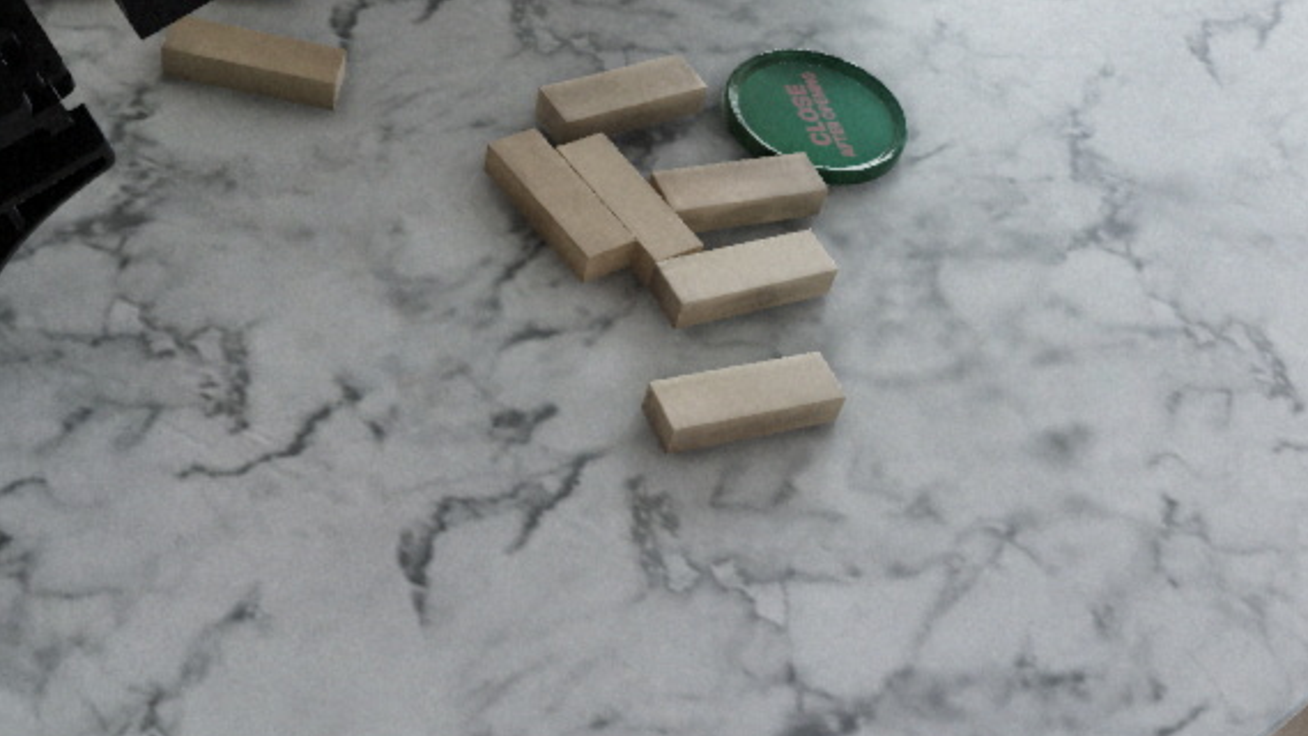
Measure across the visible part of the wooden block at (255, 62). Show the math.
True size ≈ 7.7 cm
Opposite edges: (163, 43), (342, 80)
Size in pixels = sqrt((342 - 163)^2 + (80 - 43)^2) = 183 px
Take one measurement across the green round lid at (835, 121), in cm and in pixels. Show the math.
True size ≈ 8.7 cm
Opposite edges: (726, 82), (905, 146)
Size in pixels = sqrt((905 - 726)^2 + (146 - 82)^2) = 190 px
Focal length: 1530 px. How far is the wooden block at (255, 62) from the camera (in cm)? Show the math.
Depth = focal length * true size / size in pixels = 1530 * 7.7 / 183 = 64.4 cm
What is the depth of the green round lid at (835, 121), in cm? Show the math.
Depth = focal length * true size / size in pixels = 1530 * 8.7 / 190 = 70.1 cm
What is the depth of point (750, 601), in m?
0.55
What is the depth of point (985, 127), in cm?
72.9
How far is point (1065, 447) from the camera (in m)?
0.62
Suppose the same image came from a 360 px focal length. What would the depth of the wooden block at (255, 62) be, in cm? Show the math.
Depth = focal length * true size / size in pixels = 360 * 7.7 / 183 = 15.1 cm
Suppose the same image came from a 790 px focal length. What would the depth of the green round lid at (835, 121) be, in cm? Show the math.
Depth = focal length * true size / size in pixels = 790 * 8.7 / 190 = 36.2 cm
